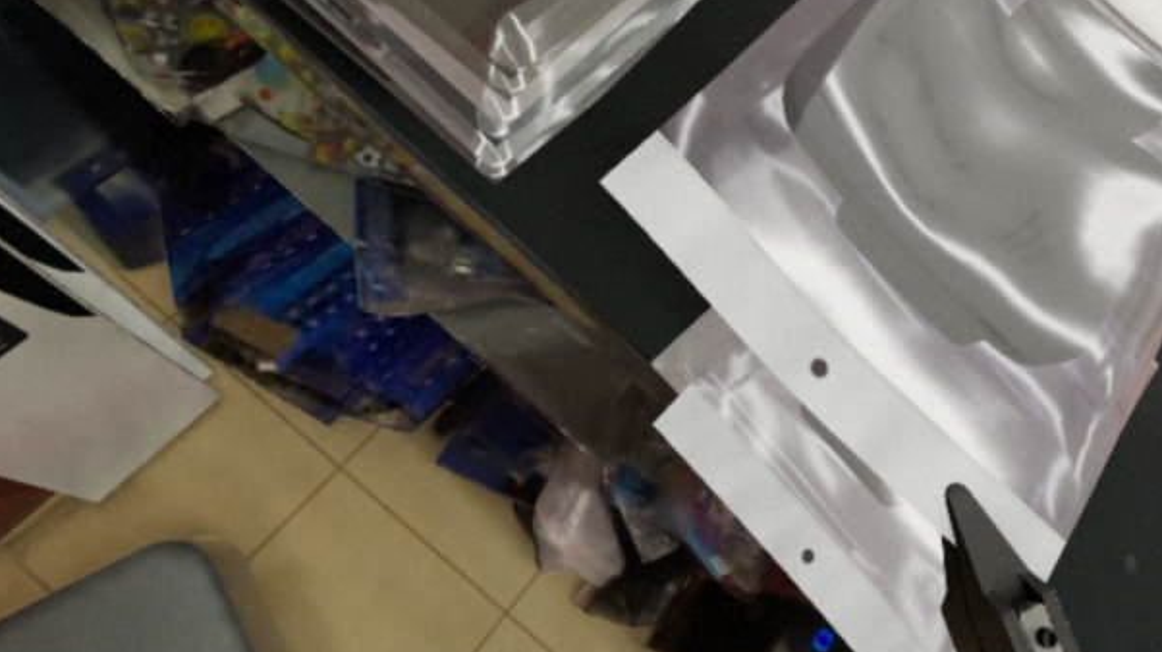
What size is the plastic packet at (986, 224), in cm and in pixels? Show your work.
True size ≈ 17.3 cm
Endpoints: (770, 26), (1148, 372)
Apparent size = √((1148 − 770)² + (372 − 26)²) = 512 px
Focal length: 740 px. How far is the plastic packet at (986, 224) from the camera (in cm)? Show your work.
Distance = focal length × true size ÷ apparent size = 740 × 17.3 ÷ 512 = 25.0 cm
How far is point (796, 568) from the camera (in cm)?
32.1
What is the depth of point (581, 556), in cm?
109.0
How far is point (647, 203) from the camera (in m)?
0.22
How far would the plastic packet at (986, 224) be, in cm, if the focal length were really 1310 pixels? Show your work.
Distance = focal length × true size ÷ apparent size = 1310 × 17.3 ÷ 512 = 44.3 cm
